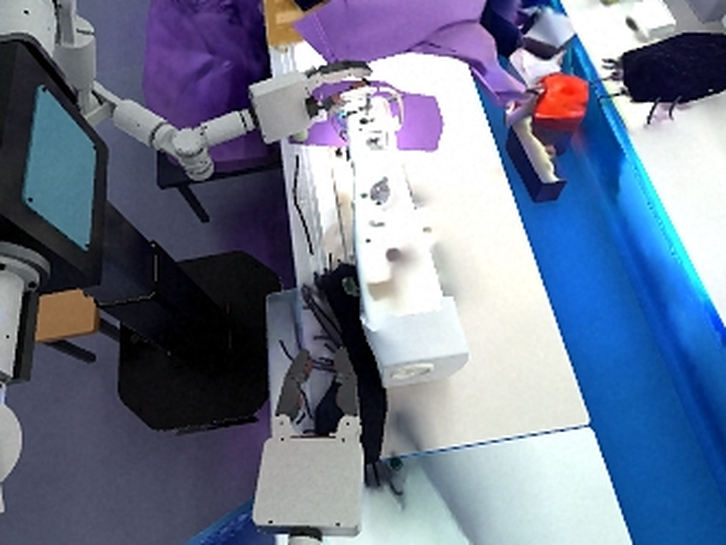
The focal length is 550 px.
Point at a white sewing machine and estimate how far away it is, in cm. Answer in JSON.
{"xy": [402, 328], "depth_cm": 92.6}
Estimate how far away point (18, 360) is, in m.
0.738
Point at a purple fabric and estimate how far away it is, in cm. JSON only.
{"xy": [365, 31], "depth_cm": 150.4}
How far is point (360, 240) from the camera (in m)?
1.011
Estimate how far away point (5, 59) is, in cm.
79.0
